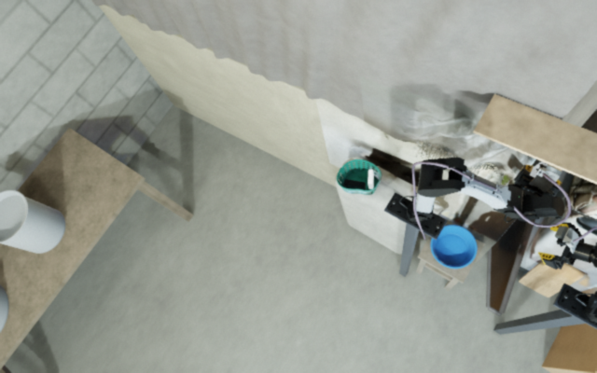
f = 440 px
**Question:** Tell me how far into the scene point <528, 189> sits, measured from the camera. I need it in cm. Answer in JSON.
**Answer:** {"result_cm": 127}

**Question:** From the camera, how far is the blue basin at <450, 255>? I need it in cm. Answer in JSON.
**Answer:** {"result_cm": 225}

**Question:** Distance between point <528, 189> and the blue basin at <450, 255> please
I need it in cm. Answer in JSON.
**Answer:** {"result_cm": 104}

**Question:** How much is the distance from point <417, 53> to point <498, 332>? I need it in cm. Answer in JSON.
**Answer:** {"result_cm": 193}

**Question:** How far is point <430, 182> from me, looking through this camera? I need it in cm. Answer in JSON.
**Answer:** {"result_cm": 121}

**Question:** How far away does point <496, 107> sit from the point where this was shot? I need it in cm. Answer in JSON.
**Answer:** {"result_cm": 128}

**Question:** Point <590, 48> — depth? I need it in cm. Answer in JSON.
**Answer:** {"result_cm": 93}

